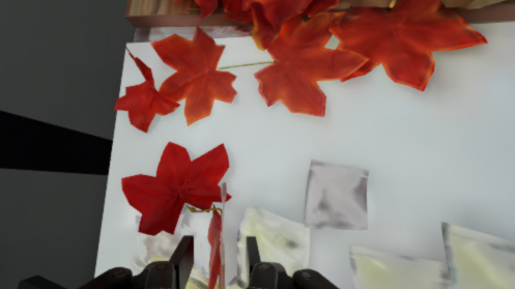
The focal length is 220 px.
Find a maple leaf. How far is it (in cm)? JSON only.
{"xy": [442, 28], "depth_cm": 23.2}
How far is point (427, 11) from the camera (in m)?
0.238
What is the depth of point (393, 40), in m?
0.245
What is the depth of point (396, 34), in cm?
24.4
